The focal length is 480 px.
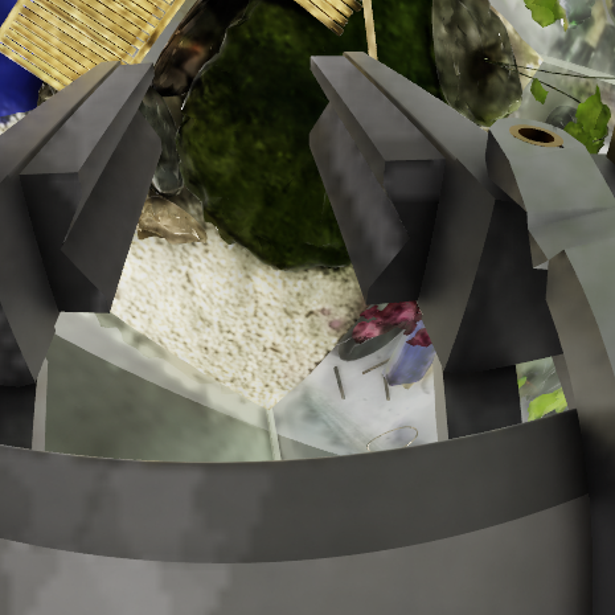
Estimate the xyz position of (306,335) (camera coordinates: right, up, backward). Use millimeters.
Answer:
(-1, -14, -240)

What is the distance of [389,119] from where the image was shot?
2.40 inches

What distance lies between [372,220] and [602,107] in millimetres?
65

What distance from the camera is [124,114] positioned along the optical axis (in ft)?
0.215

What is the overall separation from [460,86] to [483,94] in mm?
10

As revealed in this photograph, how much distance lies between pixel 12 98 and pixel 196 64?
10.3 cm

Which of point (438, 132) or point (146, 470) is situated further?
point (438, 132)

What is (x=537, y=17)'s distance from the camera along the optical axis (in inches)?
3.65

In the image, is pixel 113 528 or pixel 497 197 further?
pixel 497 197

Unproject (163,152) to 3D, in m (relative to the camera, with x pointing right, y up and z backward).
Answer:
(-0.059, 0.063, -0.181)

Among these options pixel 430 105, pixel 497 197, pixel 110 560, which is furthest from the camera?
pixel 430 105

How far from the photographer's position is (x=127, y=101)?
6.7cm

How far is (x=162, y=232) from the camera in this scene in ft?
0.664

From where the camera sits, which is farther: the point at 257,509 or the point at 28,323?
the point at 28,323

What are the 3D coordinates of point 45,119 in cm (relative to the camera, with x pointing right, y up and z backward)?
(-3.7, 2.5, -5.7)

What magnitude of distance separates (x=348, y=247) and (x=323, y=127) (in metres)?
0.037

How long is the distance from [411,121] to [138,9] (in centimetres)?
13.2

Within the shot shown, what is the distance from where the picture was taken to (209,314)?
23.0 centimetres

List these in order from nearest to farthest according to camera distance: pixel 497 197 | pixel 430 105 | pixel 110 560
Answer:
pixel 110 560, pixel 497 197, pixel 430 105

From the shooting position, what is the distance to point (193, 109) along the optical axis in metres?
0.166

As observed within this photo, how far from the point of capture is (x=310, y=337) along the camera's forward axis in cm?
24.1

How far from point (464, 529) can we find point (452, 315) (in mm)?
37

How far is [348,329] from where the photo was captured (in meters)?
0.243
